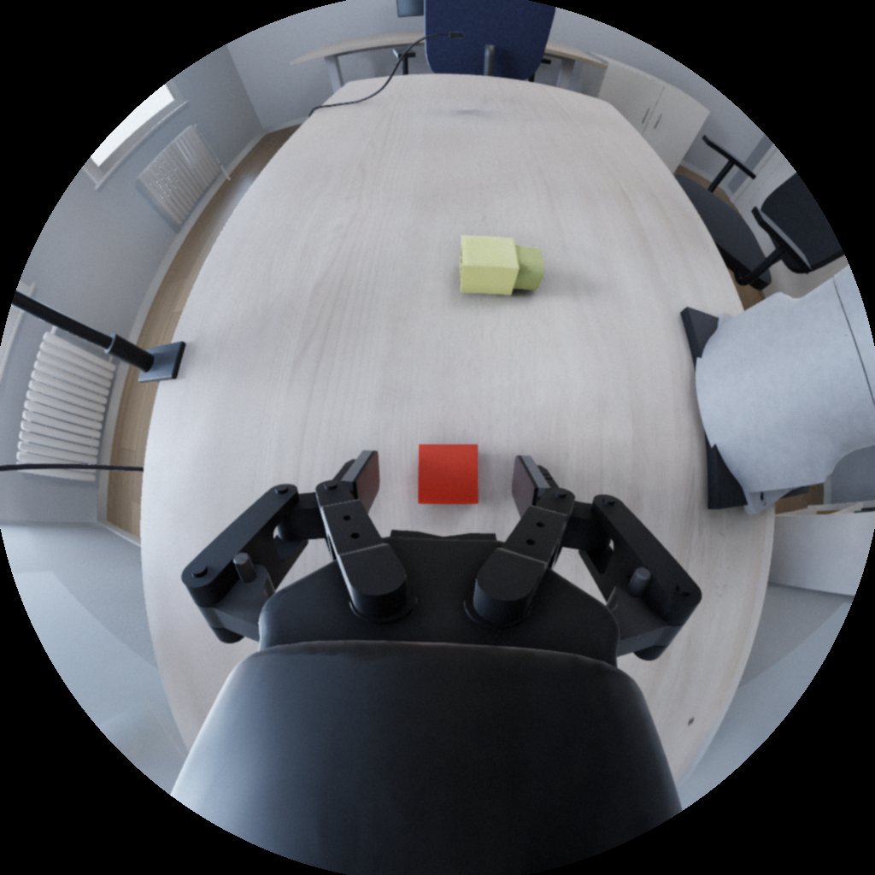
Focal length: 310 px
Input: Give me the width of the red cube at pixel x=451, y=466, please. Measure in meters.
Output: 0.030 meters
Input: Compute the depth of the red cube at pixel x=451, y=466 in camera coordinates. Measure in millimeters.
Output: 153 millimeters
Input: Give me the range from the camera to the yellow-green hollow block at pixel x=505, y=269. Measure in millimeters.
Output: 175 millimeters
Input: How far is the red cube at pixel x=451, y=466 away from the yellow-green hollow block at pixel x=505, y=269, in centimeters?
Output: 13.0 centimeters
